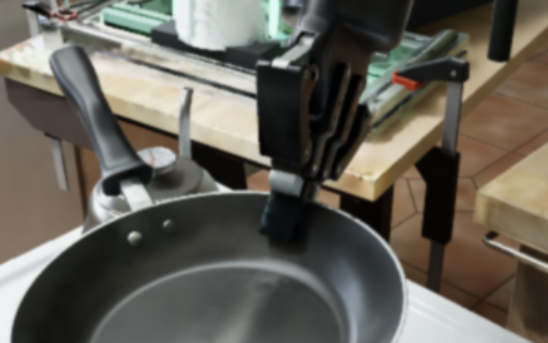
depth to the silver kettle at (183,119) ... 73.4 cm
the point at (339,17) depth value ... 50.1 cm
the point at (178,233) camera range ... 53.7 cm
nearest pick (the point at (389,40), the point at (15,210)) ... the point at (389,40)
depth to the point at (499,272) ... 225.3 cm
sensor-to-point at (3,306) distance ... 70.5 cm
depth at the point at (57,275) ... 49.5 cm
